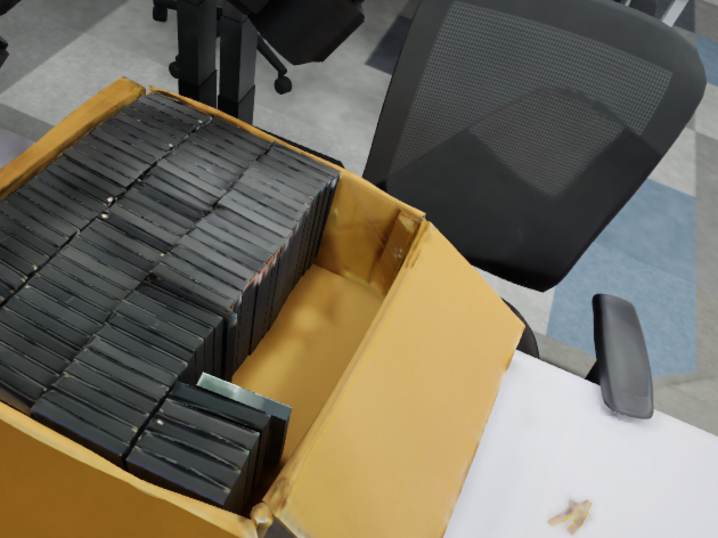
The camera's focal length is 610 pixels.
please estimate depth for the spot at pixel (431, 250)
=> Around 29.5 in
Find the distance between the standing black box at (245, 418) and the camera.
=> Around 22.3 in
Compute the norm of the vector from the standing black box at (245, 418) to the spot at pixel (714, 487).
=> Around 27.1 in
